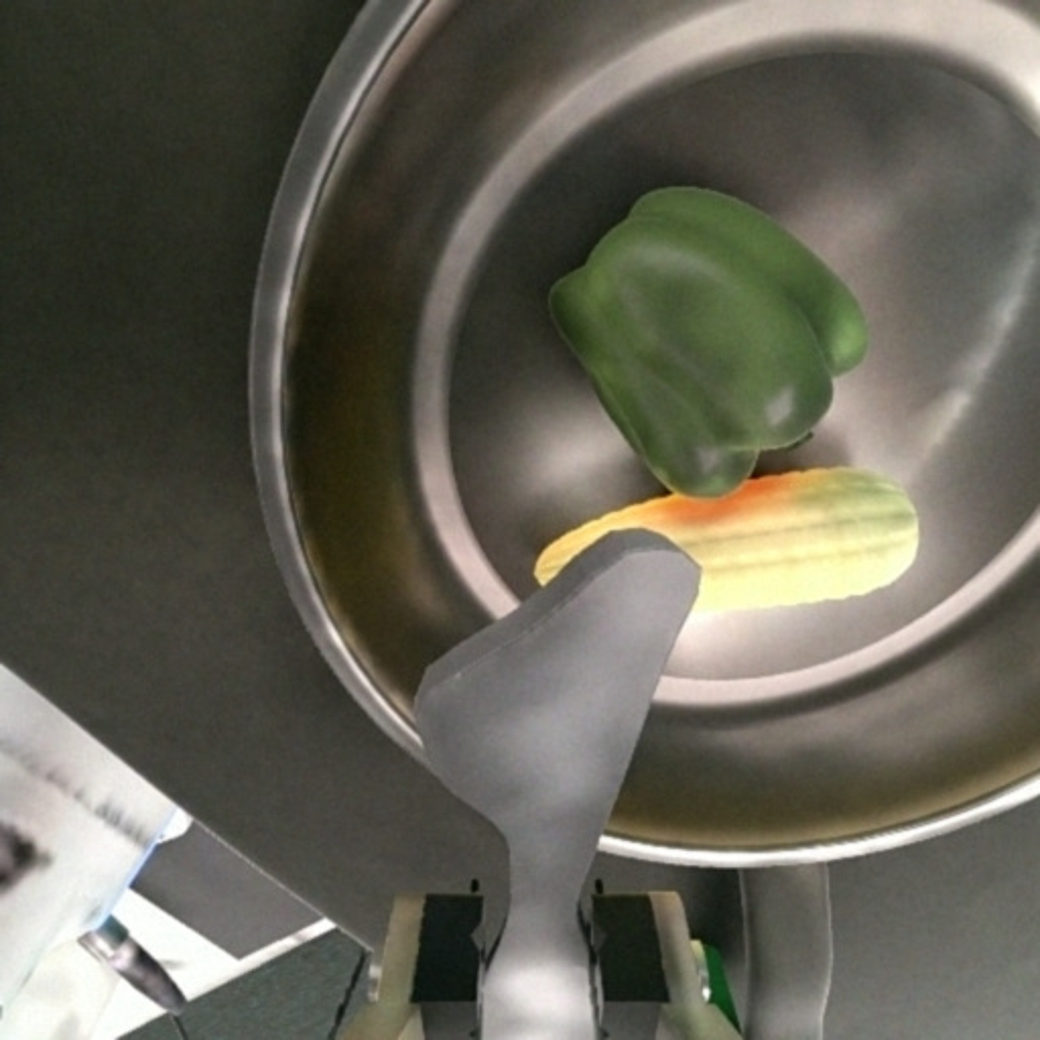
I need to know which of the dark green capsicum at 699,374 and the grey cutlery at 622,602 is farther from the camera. dark green capsicum
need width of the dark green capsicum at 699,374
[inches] 2.1
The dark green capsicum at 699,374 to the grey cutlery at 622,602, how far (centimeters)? 5.7
